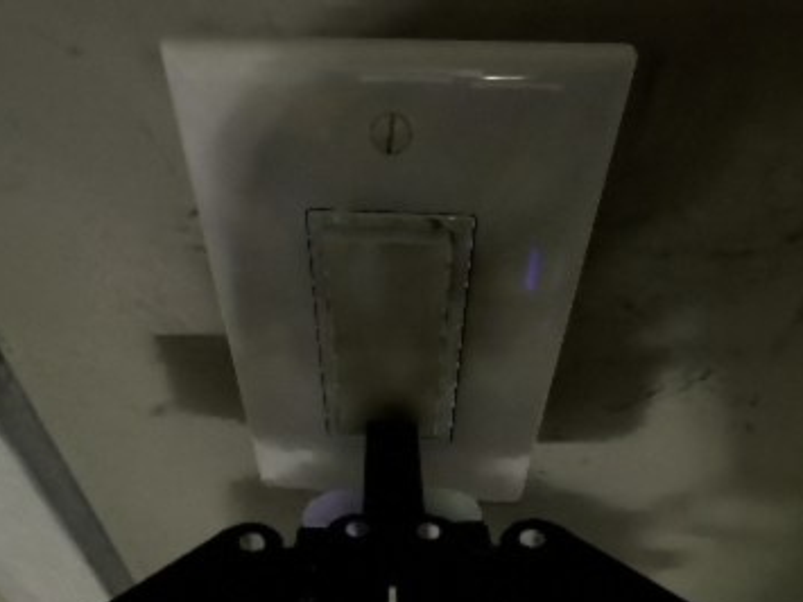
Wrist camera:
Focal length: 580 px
Test item: indicate whether the spot at pixel (71, 553) is located left or right of the gripper.
Answer:
left
Does the extended centerline of the gripper come within 5 centimeters of the spot at pixel (35, 469)? True or false?
Answer:
false
up or down in the cam view to aim at the spot at pixel (71, 553)
Answer:
down
